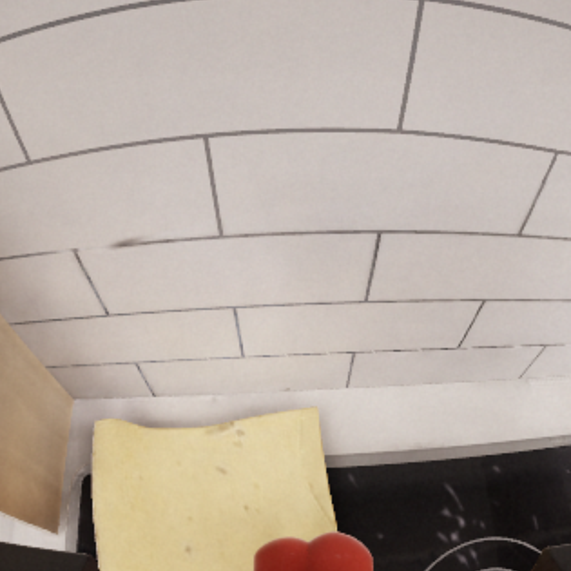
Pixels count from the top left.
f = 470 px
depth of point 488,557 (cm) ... 17
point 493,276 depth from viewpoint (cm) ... 16
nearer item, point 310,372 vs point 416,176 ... point 416,176
